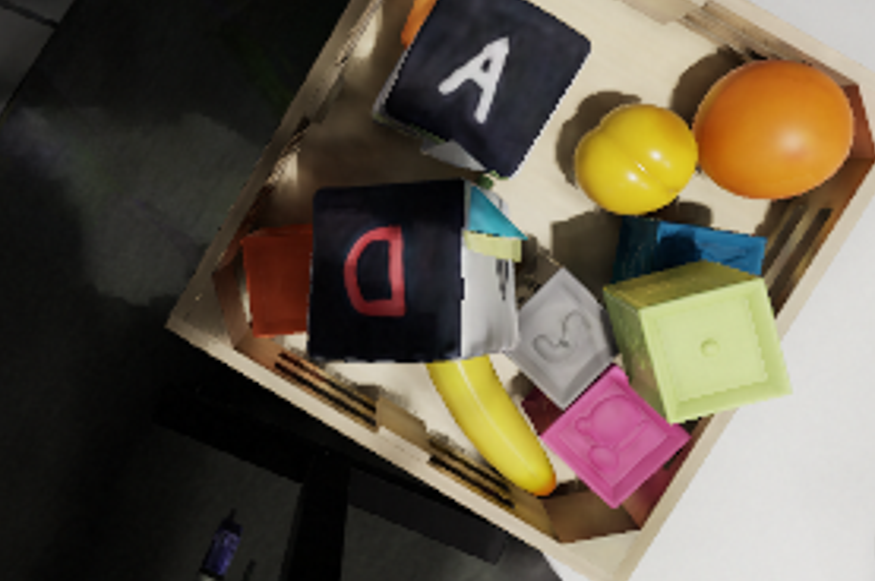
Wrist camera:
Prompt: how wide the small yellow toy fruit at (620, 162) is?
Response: about 6.1 centimeters

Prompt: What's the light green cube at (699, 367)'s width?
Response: about 7.4 centimeters

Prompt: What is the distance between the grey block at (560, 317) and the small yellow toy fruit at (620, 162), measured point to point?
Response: about 8.5 centimeters

